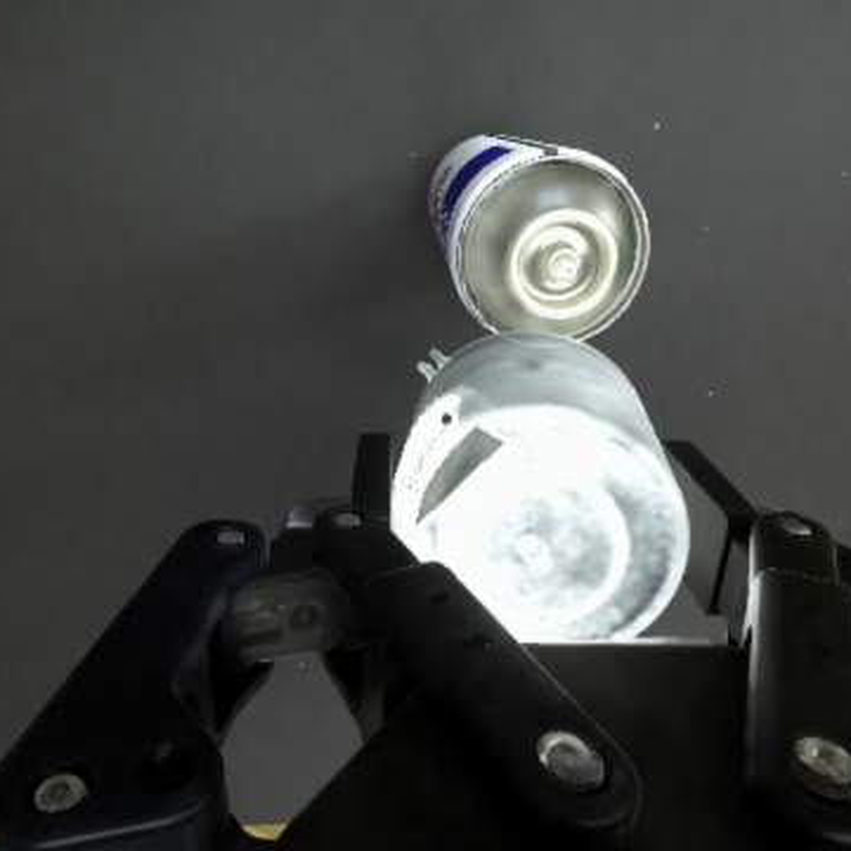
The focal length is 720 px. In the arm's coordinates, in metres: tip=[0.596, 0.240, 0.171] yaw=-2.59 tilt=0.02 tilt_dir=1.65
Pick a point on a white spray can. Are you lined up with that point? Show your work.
White spray can: at (523, 199)
Spot straight below the gripper: (447, 268)
Gap right in the image ~ 0.007 m
Gap up in the image ~ 0.053 m
Image right, in the arm's axes = (cos(yaw), sin(yaw)) = (cos(-2.59), sin(-2.59)) = (-0.852, -0.524)
Image up, in the arm's axes = (-sin(yaw), cos(yaw)) = (0.524, -0.852)
Move = gap right * image right + gap up * image up = 0.007 * (-0.852, -0.524) + 0.053 * (0.524, -0.852) = (0.022, -0.049) m
Target = tip + move = (0.596, 0.240) + (0.022, -0.049) = (0.618, 0.191) m
Length of the move = sqrt(0.022**2 + (-0.049)**2) = 0.054 m
Lined up (within 0.02 m)? 0.054 >= 0.02, so no
